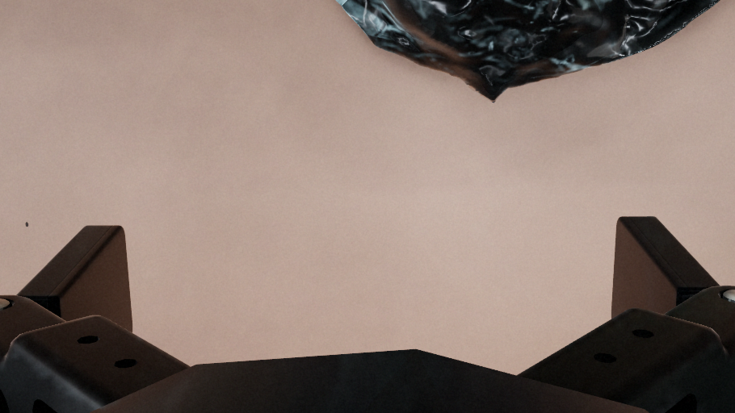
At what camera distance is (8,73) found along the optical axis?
2.184ft

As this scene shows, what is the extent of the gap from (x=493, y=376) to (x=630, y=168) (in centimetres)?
62.7

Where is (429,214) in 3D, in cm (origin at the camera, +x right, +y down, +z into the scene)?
(4.3, 0.5, 67.4)

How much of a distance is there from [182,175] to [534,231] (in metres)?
0.245

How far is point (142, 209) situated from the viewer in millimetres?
684

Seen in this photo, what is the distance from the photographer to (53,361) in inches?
4.15

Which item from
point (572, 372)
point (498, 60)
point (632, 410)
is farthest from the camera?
point (498, 60)

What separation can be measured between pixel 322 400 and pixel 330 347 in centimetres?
65.6

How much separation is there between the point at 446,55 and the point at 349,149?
0.105m

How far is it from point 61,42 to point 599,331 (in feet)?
1.991

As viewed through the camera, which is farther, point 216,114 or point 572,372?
point 216,114

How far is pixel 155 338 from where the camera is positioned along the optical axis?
70.7 cm

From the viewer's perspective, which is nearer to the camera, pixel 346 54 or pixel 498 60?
pixel 498 60

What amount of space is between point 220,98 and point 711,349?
1.886 ft

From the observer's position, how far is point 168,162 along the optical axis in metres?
0.675

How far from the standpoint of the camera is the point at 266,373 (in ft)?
0.185

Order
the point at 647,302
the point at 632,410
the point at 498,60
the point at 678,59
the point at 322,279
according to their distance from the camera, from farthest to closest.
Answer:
the point at 322,279 → the point at 678,59 → the point at 498,60 → the point at 647,302 → the point at 632,410

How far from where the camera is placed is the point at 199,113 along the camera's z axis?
0.666m

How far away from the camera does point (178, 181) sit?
67.8 centimetres

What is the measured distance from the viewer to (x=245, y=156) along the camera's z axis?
0.671 m

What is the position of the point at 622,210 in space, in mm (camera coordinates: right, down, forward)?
(174, 3, 667)

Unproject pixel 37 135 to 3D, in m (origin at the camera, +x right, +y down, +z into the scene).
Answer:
(-0.227, -0.049, 0.675)

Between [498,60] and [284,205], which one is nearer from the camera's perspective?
[498,60]
